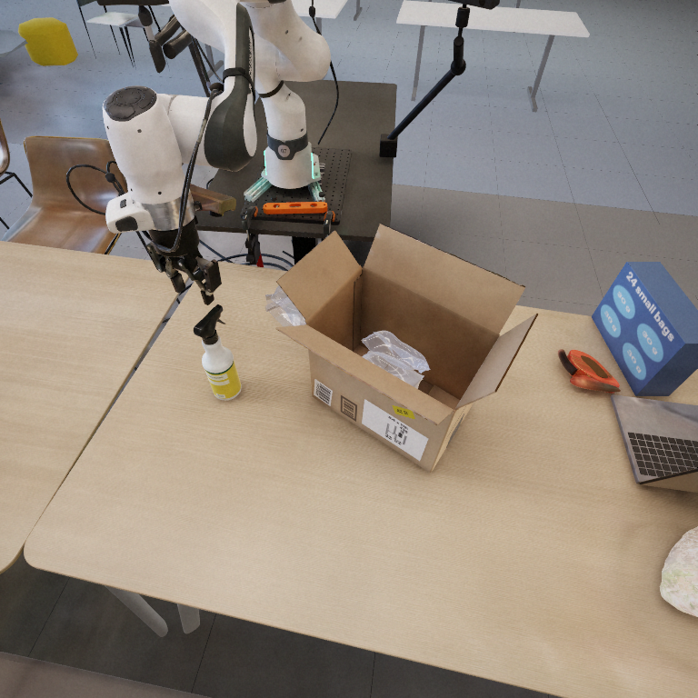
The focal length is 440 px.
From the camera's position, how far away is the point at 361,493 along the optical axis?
917 mm

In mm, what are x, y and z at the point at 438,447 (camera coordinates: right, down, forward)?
(174, 192, 859)

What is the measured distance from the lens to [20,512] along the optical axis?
88.0 cm

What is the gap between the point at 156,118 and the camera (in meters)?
0.581

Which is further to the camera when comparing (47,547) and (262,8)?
(262,8)

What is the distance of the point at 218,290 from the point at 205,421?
1.471 feet

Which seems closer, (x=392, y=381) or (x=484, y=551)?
(x=392, y=381)

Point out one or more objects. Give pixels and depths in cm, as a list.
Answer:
- white spray bottle (224, 384): 101.0 cm
- blue package (654, 320): 101.8 cm
- spirit level (289, 208): 131.0 cm
- clear plastic packaging (402, 355): 101.4 cm
- brown cardboard box (425, 289): 91.3 cm

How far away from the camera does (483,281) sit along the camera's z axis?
2.800 feet

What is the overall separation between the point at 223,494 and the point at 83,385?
47.4 cm

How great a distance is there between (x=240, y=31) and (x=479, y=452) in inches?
35.46

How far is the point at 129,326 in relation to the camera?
3.967 feet

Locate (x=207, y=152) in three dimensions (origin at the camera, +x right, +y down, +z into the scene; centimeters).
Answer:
(-21.0, -29.3, 65.8)

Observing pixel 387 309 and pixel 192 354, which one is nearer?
pixel 387 309

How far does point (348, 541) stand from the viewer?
33.72 inches

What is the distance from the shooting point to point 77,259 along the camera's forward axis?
138.8 centimetres

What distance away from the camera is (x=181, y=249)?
28.42 inches

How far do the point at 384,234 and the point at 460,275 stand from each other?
185mm
